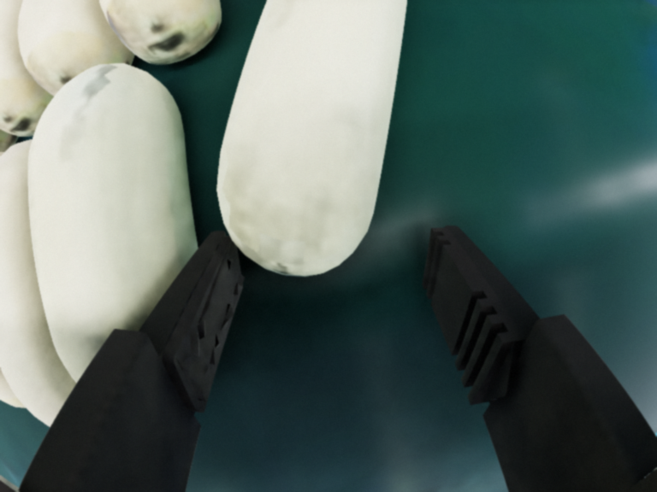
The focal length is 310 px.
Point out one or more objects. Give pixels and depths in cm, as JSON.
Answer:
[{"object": "white rounded shell", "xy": [284, 131], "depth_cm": 4.2}]

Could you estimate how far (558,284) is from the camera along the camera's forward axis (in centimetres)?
8.7

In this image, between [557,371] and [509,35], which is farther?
[509,35]

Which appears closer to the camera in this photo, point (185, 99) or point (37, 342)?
point (37, 342)

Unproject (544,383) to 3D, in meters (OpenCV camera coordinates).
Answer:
(0.028, 0.018, 0.030)

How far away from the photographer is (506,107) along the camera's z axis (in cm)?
8.3

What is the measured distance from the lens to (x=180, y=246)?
70 mm

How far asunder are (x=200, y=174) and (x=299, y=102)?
0.178 ft

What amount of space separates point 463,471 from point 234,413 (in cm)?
9.1

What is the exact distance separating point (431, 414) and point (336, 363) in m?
0.04

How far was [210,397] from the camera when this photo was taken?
0.289 feet

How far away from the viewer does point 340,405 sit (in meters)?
0.09

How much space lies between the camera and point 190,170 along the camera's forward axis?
0.08 m

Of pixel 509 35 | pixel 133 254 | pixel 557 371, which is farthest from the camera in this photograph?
pixel 509 35

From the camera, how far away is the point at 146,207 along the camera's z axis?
0.186ft

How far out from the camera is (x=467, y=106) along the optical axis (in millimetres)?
83

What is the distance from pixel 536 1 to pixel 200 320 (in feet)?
0.53

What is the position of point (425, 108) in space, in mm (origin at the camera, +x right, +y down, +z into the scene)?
(29, -41, 83)
